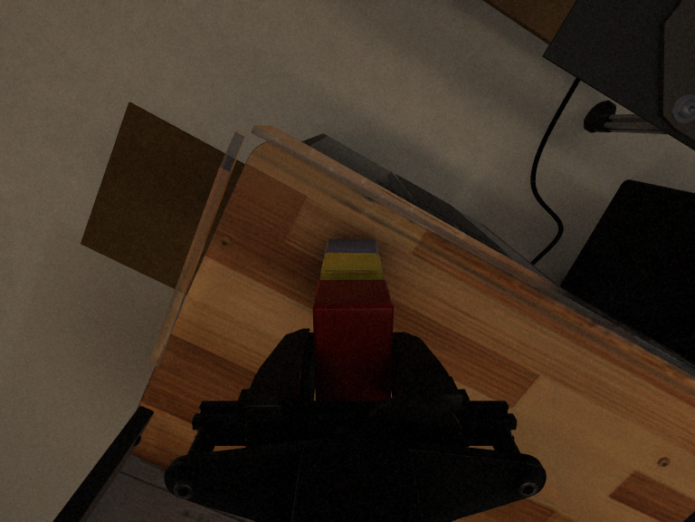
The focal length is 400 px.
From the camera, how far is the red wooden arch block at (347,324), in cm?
14.8
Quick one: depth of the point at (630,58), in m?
0.151
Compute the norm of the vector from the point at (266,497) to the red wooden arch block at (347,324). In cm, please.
6.0
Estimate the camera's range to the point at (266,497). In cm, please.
11.0
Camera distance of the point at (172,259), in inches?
31.8
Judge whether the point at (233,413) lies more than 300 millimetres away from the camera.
no
